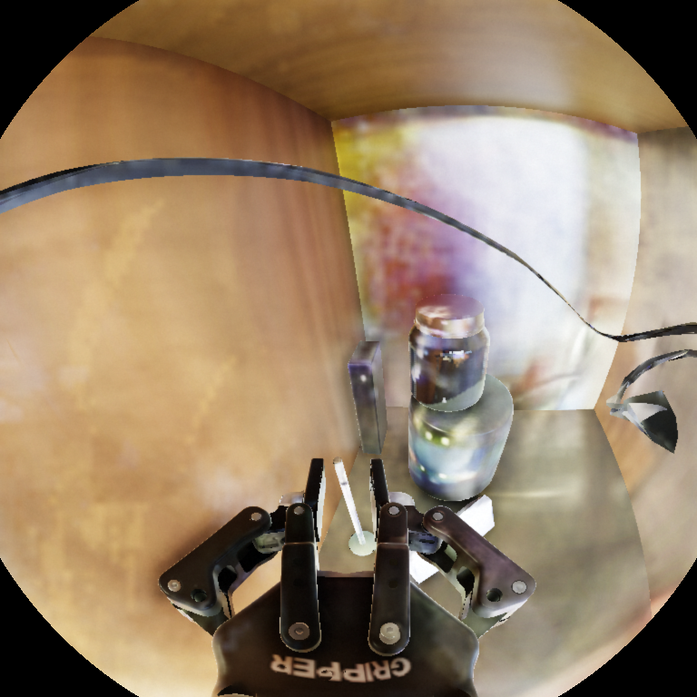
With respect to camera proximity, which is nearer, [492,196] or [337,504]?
[492,196]

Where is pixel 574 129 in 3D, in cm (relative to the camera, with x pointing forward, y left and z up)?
(14.3, -21.2, 20.6)

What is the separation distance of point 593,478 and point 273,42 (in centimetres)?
43.4

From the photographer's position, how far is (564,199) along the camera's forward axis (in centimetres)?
18.5

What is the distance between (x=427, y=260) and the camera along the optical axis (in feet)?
0.86

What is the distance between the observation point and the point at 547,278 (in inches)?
9.07

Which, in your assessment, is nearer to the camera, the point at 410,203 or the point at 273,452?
the point at 410,203

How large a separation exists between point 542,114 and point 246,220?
27.6 centimetres

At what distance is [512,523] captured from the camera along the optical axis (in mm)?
195

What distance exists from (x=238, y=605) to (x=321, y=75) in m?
0.32

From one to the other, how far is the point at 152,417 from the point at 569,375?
39.4 cm

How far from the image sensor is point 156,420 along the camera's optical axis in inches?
3.14

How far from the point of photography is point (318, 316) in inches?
8.08

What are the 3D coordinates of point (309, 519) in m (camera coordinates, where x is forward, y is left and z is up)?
(0.100, 0.016, -0.071)

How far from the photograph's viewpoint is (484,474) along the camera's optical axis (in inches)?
8.24

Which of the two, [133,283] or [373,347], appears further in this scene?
[373,347]

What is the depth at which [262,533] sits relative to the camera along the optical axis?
3.74 inches

